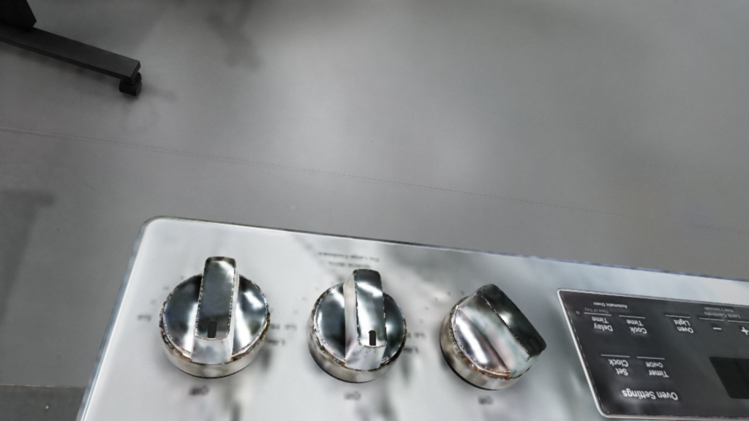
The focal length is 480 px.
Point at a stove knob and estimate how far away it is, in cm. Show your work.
Location: (355, 332)
Opposite edges: (329, 288), (382, 375)
Apparent size = √((382 − 329)² + (375 − 288)²) = 102 px
Real size ≈ 5.0 cm
Distance = focal length × real size ÷ apparent size = 480 × 5.0 ÷ 102 = 23.5 cm
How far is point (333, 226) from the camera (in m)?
1.268
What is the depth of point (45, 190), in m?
1.118
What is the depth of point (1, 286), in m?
1.018
